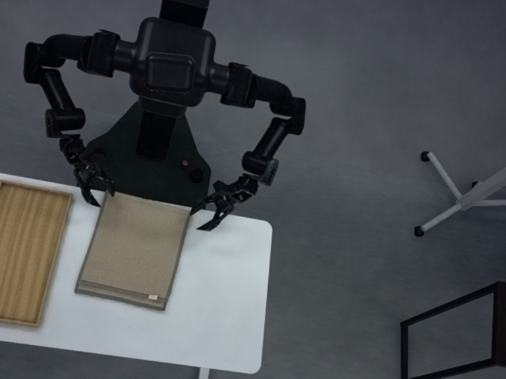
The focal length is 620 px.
Q1. Test: the brown towel seen at (145, 249) width greater than 20 cm?
A1. Yes

Q2. How far does the brown towel seen at (145, 249) lie from the point of view of this shot? Use a full sentence.
A2. From the lens, the brown towel seen at (145, 249) is about 230 cm away.

Q3. So how far is the brown towel seen at (145, 249) from the wooden tray seen at (62, 227)? Use a full sentence.
A3. The real-world distance between the brown towel seen at (145, 249) and the wooden tray seen at (62, 227) is approximately 31 cm.

